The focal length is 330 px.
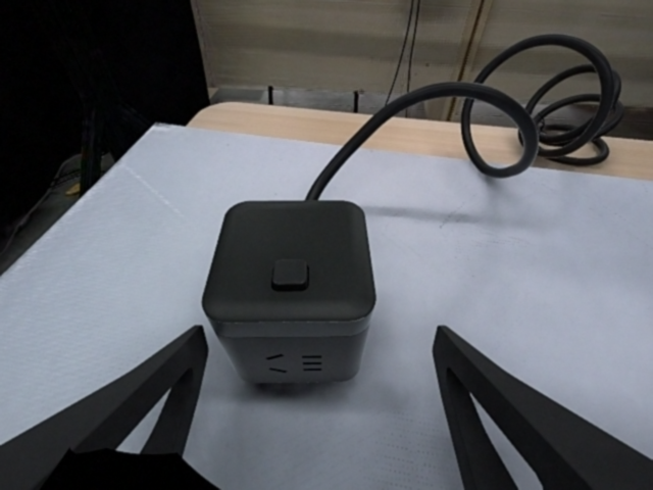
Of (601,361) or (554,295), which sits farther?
(554,295)

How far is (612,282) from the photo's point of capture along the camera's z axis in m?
0.190

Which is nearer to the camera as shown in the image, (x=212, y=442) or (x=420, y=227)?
(x=212, y=442)

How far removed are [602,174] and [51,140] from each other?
5.441 feet

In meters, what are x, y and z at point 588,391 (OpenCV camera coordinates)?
(0.117, 0.066, 0.149)

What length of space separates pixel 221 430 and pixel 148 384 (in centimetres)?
6.3

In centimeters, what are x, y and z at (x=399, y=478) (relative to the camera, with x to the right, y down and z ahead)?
(2.8, 8.9, 12.6)

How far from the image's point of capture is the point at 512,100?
169 mm

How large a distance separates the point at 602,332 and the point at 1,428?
0.908ft

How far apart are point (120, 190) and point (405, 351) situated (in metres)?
0.222

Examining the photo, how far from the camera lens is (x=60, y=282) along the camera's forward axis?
0.186 metres

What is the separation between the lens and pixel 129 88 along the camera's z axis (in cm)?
120.5

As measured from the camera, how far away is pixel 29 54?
1.095m

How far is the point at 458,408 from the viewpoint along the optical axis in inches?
4.22

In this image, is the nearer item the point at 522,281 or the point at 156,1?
the point at 522,281

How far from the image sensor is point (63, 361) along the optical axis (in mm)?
155

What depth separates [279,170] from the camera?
10.11 inches
